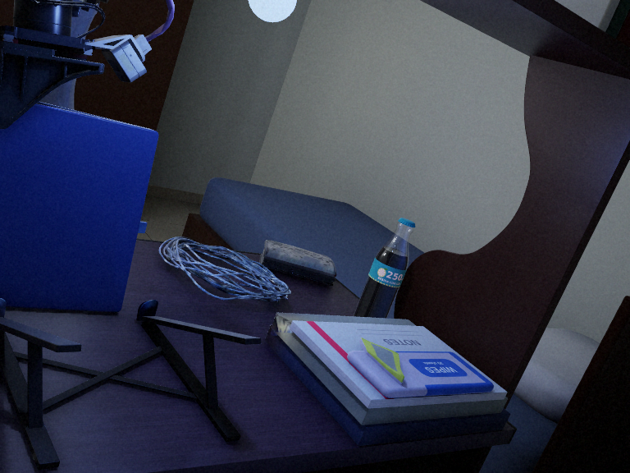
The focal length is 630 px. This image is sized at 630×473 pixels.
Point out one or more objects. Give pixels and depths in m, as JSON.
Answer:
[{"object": "glass cola bottle", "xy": [387, 285], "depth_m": 1.014}, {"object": "thick grey book", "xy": [322, 371], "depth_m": 0.767}, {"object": "wipes packet", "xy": [422, 381], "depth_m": 0.750}, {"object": "black laptop stand", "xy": [29, 417], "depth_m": 0.548}]

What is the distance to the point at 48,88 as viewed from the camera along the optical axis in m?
0.648

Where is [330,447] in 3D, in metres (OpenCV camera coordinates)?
(0.017, 0.230, 0.691)

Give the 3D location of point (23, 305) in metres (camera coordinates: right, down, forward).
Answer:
(-0.335, 0.079, 0.727)

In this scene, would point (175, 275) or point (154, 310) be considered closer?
point (154, 310)

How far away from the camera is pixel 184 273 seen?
3.291 ft

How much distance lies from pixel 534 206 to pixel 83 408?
63.7cm

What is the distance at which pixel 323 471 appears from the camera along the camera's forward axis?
0.757m

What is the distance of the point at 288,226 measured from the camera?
8.226ft

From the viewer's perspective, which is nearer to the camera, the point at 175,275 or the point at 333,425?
the point at 333,425

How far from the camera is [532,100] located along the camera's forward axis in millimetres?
913

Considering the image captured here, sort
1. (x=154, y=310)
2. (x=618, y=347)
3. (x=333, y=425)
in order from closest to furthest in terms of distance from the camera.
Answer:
(x=333, y=425) < (x=154, y=310) < (x=618, y=347)

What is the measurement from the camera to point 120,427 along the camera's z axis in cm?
59.9

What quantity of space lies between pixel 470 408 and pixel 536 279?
20.2 centimetres

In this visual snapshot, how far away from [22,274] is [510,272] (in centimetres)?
64.1

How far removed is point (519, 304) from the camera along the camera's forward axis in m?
0.890

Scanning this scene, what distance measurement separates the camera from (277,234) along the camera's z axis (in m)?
2.397

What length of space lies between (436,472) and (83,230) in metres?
0.585
